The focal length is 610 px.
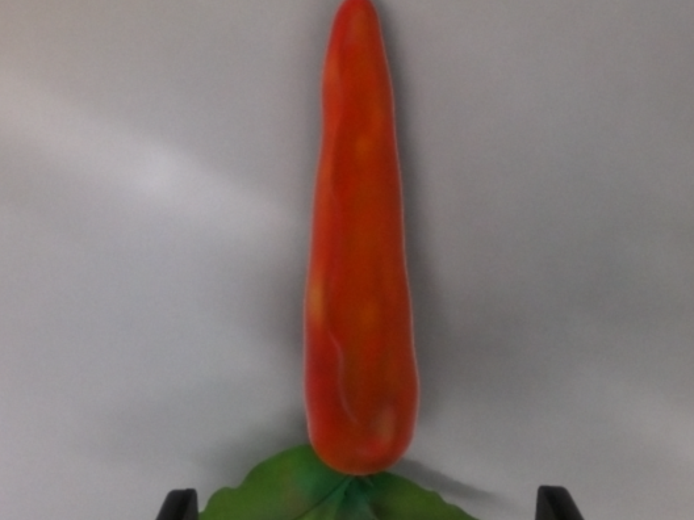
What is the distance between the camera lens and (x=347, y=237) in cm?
20.4

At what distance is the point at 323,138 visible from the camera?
0.684 feet

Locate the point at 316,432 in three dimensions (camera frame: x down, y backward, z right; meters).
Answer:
(0.063, -0.221, -0.011)

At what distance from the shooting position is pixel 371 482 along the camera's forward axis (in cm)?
24.4

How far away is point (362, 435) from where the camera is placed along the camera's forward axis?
211 millimetres

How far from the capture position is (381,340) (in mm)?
208

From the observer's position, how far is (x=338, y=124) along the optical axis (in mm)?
202

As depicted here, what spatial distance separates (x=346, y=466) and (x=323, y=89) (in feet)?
0.435

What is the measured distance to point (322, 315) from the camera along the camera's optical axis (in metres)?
0.209

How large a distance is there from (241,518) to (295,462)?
0.091 feet

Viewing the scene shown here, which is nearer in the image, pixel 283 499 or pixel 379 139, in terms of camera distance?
pixel 379 139

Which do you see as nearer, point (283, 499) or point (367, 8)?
point (367, 8)

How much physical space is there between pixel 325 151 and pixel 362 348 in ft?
0.225

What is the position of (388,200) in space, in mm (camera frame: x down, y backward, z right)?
(-20, -205, 14)

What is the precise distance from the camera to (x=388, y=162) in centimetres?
20.5

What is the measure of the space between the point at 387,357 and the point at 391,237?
0.042 metres

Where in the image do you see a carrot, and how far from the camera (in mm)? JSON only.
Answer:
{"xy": [346, 357], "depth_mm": 208}
